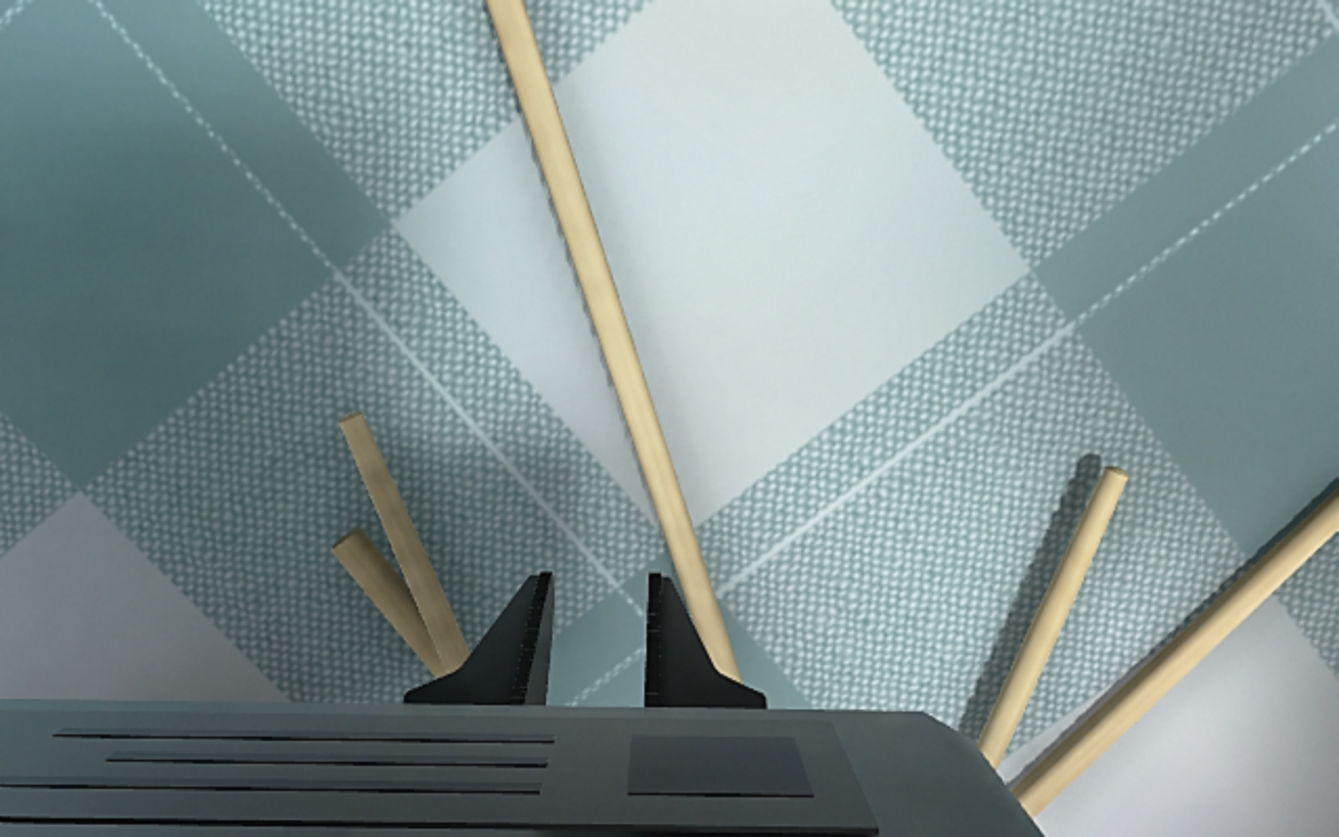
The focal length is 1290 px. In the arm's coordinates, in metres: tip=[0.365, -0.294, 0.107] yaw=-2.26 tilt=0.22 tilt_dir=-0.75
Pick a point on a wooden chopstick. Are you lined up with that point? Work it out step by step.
Wooden chopstick: at (1084, 745)
Where the gripper would land: (611, 478)
Error right in the image ~ 0.086 m
Error up in the image ~ -0.050 m
Image right, in the arm's axes = (cos(yaw), sin(yaw)) = (cos(-2.26), sin(-2.26)) = (-0.636, -0.772)
Image up, in the arm's axes = (-sin(yaw), cos(yaw)) = (0.772, -0.636)
Move = error right * image right + error up * image up = 0.086 * (-0.636, -0.772) + (-0.050) * (0.772, -0.636) = (-0.093, -0.035) m
Target = tip + move = (0.365, -0.294) + (-0.093, -0.035) = (0.272, -0.329) m
Length of the move = sqrt((-0.093)**2 + (-0.035)**2) = 0.099 m
Lined up (within 0.02 m)? 0.099 >= 0.02, so no
